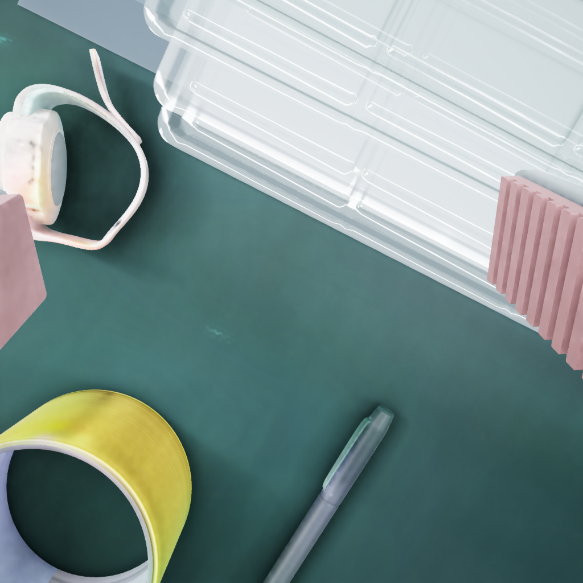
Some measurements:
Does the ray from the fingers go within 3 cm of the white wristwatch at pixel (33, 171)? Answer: No
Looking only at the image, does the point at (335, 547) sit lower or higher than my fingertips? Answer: The point at (335, 547) is lower in the image.
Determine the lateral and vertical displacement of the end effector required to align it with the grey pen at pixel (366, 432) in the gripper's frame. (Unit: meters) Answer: The alignment correction needed for the grey pen at pixel (366, 432) in the end effector's frame is 0.038 m to the right and 0.111 m down.
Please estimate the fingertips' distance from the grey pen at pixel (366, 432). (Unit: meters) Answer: Measured at the fingertips, my distance to the grey pen at pixel (366, 432) is 0.134 m.
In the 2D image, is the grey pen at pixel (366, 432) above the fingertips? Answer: No.
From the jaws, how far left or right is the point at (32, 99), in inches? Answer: The left/right gap between the gripper fingers and the point at (32, 99) measures 3.1 in to the left.
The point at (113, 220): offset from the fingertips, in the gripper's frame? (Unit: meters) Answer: In the end effector's own frame, reaching the point at (113, 220) takes a move of 0.063 m to the left, 0.033 m down and 0.107 m forward.
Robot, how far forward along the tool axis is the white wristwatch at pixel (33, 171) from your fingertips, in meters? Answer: Counting only the direction the gripper points, the white wristwatch at pixel (33, 171) is ahead of the jaw tips by 0.074 m.
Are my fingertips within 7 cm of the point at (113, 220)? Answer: No
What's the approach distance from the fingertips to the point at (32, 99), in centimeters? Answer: The point at (32, 99) lies ahead of the gripper tips, along the gripper axis, by 8.8 cm.
